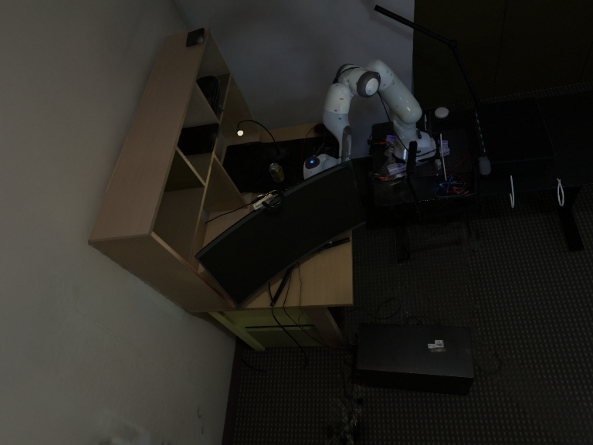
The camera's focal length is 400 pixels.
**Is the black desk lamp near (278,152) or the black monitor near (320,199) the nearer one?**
The black monitor

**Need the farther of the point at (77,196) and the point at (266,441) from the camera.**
The point at (266,441)

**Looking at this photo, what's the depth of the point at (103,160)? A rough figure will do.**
Roughly 161 centimetres

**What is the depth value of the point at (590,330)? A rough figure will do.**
Roughly 220 centimetres

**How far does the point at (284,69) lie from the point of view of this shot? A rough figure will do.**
Roughly 263 centimetres

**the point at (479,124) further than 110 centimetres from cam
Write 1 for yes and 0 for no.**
1

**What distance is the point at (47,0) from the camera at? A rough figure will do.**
Roughly 142 centimetres

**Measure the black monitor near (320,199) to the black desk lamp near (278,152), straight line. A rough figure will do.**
Roughly 84 centimetres

